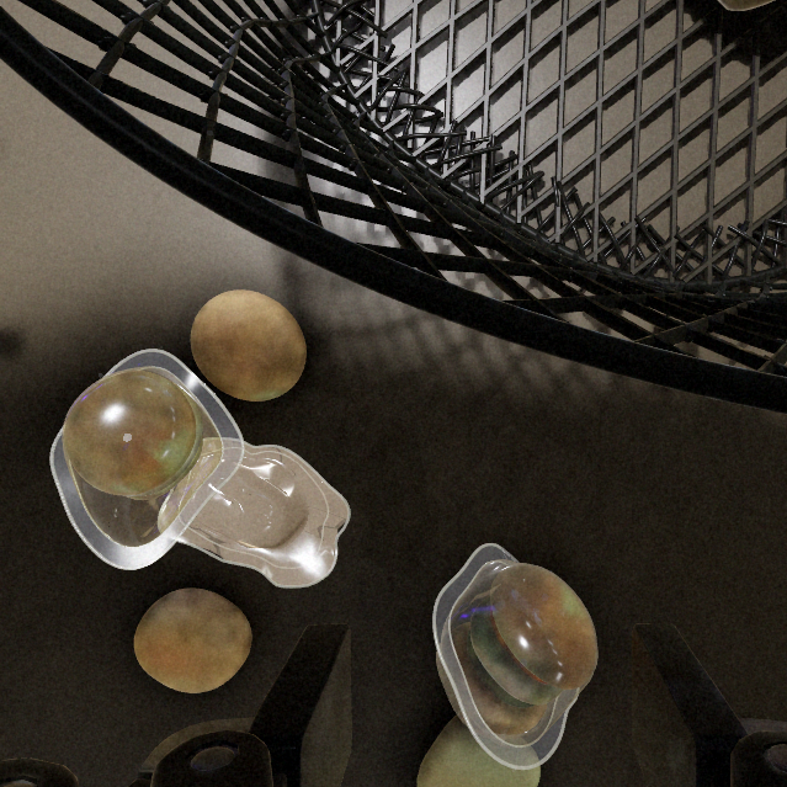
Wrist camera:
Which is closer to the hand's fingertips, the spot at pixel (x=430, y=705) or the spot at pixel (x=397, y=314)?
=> The spot at pixel (x=430, y=705), it's closer.
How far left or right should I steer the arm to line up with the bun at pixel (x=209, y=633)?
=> Just about 0.059 metres left.
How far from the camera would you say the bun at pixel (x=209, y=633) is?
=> Estimated at 0.152 metres.
